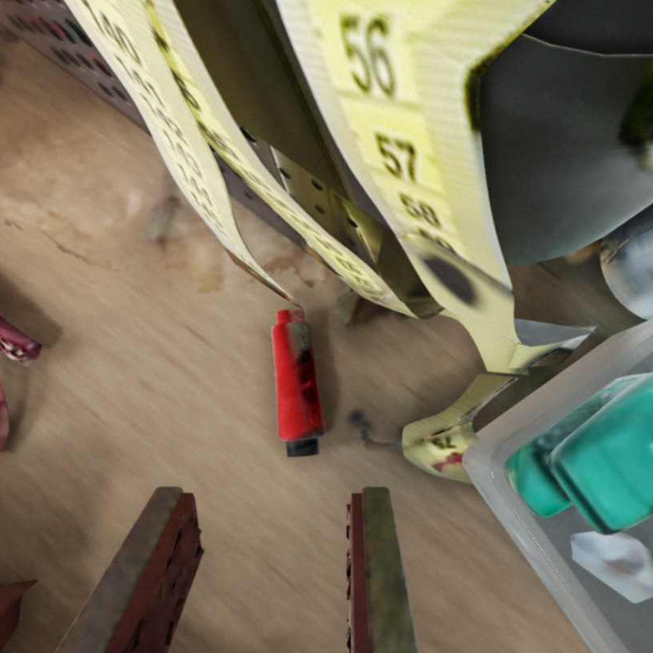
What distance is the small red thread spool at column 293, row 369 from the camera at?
The depth is 16.4 cm.
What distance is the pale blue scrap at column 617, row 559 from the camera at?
The depth is 15.9 cm.
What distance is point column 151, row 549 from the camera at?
The depth is 7.9 cm.
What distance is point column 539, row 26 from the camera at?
The depth is 5.5 cm.
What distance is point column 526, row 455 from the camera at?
The depth is 15.9 cm.
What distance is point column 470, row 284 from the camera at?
The depth is 7.6 cm.
